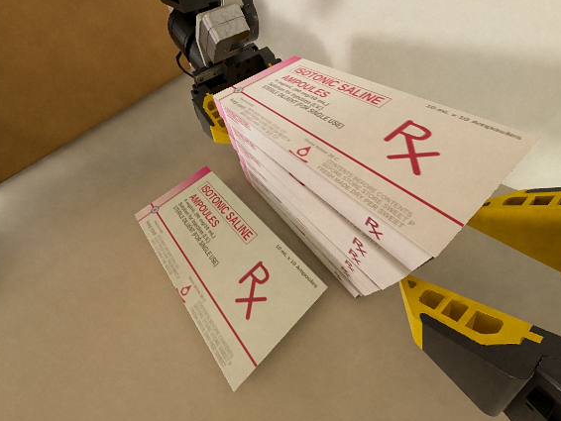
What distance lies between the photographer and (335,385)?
0.636ft

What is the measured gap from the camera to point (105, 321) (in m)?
0.232

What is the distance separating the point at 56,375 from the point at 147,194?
9.17 inches

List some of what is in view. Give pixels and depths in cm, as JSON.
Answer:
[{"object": "medicine box", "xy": [369, 271], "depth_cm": 14.9}]

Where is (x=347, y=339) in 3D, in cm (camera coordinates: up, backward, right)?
(-13.0, -21.0, 6.7)

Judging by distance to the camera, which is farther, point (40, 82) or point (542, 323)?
point (40, 82)

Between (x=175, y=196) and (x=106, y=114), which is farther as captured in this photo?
(x=106, y=114)

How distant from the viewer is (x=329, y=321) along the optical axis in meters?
0.218

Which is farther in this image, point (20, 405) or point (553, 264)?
point (20, 405)

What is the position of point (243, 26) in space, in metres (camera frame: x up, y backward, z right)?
(0.183, -0.183, -0.037)

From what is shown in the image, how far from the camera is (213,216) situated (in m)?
0.236

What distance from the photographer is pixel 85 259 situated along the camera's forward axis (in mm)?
272

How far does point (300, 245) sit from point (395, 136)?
16.6cm

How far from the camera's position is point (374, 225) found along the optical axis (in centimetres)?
11.3

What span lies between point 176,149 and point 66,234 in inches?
8.53

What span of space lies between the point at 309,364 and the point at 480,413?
0.468ft

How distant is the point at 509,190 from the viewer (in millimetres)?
274

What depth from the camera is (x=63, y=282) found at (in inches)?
10.15
